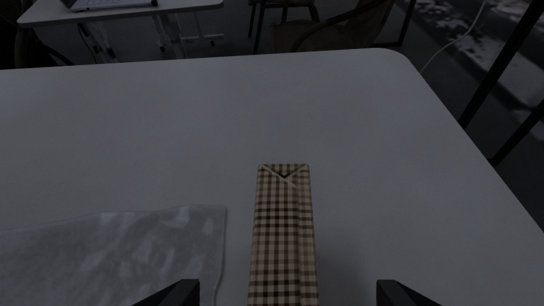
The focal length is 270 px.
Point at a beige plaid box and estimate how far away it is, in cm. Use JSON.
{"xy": [283, 240], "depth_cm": 12.9}
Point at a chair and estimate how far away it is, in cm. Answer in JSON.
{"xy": [369, 26], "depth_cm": 119.8}
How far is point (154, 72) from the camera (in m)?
0.42
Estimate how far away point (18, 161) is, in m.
0.30
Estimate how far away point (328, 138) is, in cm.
32.5
